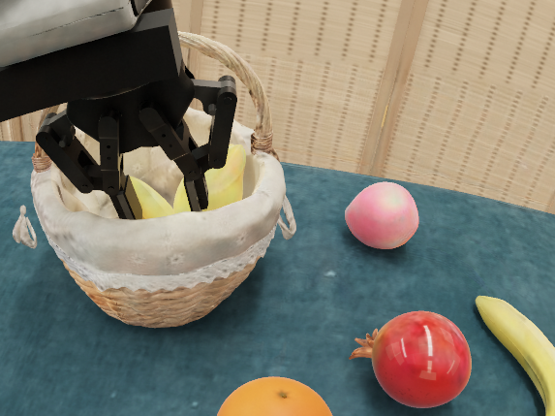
1. Estimate how far from the lens the spot at (138, 301) is. (Unit: millimeters)
~321 mm
2. Say whether the red pomegranate at (429, 370) is located less than 600 mm from the camera that shot this. (yes/no)
Yes
3. How far from the camera would you say the pink peach at (385, 214) is? (Unit: millimeters)
~465 mm
4. checking depth order, the basket at (155, 285) or the spot at (48, 71) nearer the camera?
The spot at (48, 71)
